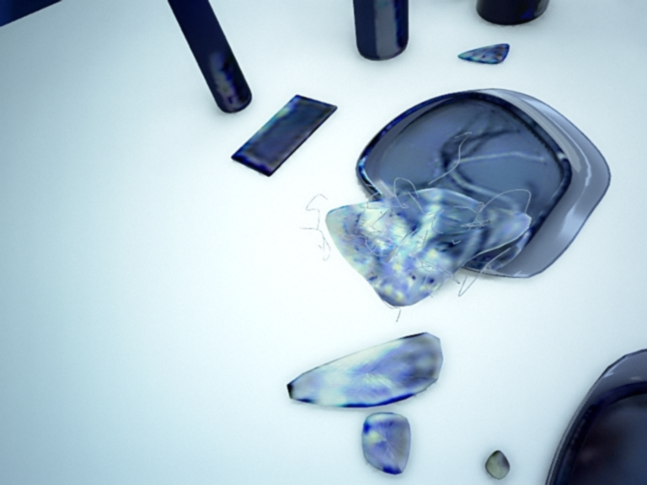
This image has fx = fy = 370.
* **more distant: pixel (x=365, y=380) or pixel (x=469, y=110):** pixel (x=469, y=110)
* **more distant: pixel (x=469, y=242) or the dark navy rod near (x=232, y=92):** the dark navy rod near (x=232, y=92)
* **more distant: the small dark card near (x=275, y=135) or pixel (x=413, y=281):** the small dark card near (x=275, y=135)
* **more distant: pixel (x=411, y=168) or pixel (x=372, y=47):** pixel (x=372, y=47)
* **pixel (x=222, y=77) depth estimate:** 33.4 centimeters
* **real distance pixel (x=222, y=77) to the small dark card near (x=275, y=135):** 6.9 centimeters
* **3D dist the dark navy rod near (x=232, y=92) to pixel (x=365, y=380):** 27.8 centimeters
